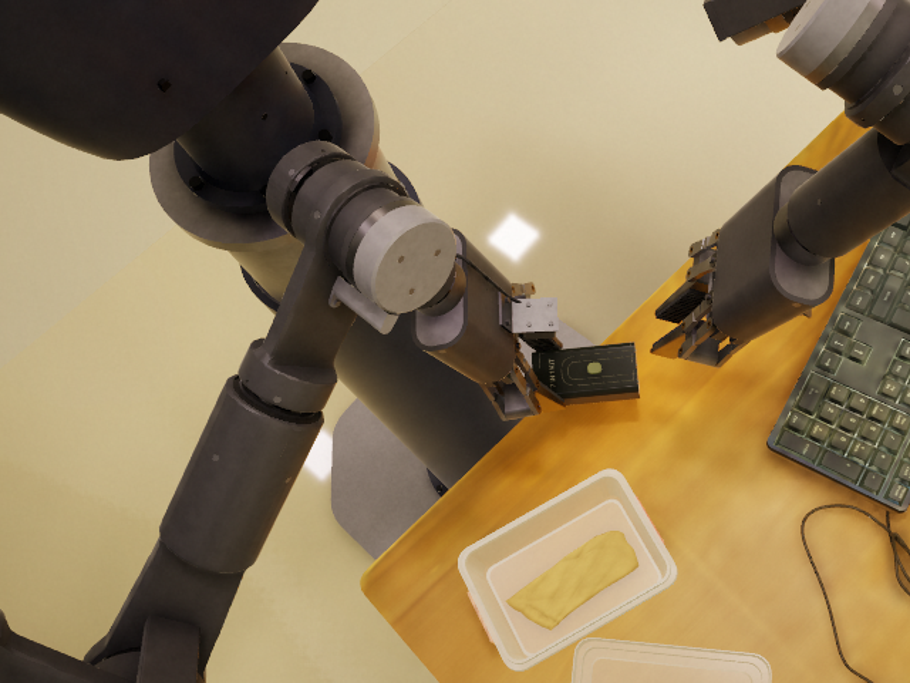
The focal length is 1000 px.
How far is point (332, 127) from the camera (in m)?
0.772
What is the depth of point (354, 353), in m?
0.974
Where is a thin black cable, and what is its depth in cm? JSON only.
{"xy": [903, 545], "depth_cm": 80.5}
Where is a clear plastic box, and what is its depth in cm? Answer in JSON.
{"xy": [556, 524], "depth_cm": 86.2}
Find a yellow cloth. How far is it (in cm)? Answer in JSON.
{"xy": [579, 576], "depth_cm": 83.8}
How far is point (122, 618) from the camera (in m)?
0.590
